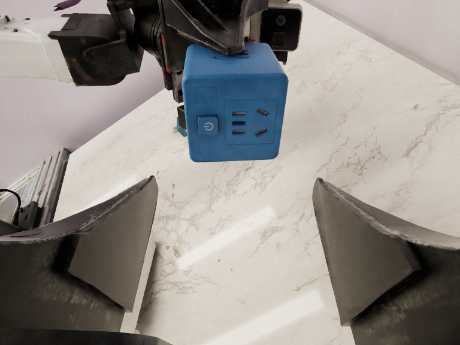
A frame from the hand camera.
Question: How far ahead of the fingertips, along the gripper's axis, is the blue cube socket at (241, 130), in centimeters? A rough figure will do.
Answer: Around 4cm forward.

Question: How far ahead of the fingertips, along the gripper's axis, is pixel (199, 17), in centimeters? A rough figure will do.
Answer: Around 14cm forward.

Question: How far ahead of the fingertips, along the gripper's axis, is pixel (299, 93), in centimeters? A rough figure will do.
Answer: Around 29cm forward.

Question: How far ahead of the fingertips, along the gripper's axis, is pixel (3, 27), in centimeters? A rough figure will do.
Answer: Around 20cm forward.

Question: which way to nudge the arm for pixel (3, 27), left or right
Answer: I'm going with left.

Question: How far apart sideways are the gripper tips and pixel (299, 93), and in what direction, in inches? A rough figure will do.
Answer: Maybe 4in right.

